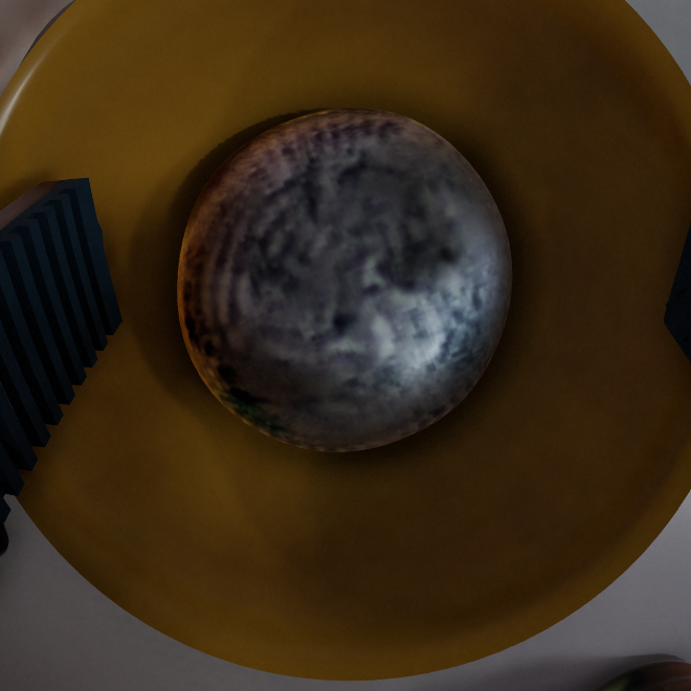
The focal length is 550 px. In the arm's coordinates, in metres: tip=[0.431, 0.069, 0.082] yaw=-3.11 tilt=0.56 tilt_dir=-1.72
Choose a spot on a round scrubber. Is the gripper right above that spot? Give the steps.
Round scrubber: pixel (362, 210)
Going straight down, the gripper lands at: (366, 267)
Offset right in the picture ≈ -0.002 m
Offset up in the picture ≈ 0.012 m
Picture right, in the arm's axes = (cos(yaw), sin(yaw)) = (cos(-3.11), sin(-3.11)) = (-1.000, -0.032)
Picture up, in the arm's axes = (-sin(yaw), cos(yaw)) = (0.032, -1.000)
Move = offset right × picture right + offset up × picture up = -0.002 × (-1.000, -0.032) + 0.012 × (0.032, -1.000) = (0.002, -0.012) m
New position = tip + move = (0.431, 0.069) + (0.002, -0.012) = (0.433, 0.057) m
Length of the move = √(0.002² + (-0.012)²) = 0.012 m
Lined up (within 0.02 m)? 0.012 < 0.02, so yes
